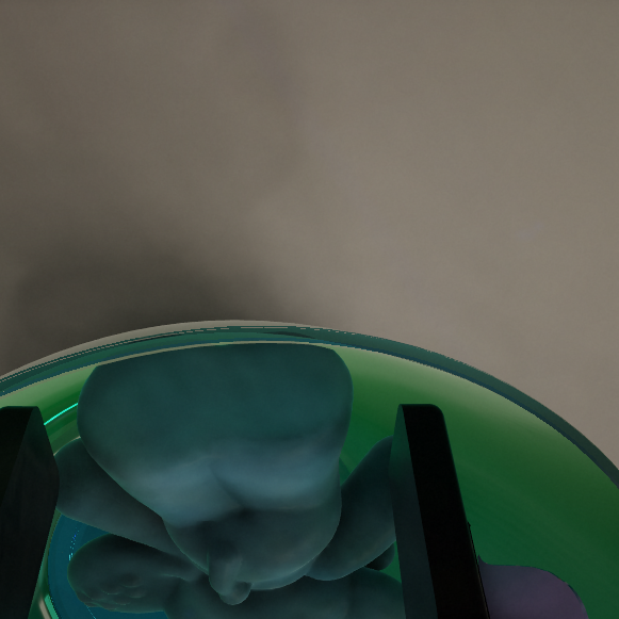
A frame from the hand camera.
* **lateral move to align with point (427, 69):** Right: 4.2 centimeters.
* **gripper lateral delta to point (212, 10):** Left: 0.4 centimeters.
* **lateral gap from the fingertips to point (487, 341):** Right: 6.0 centimeters.
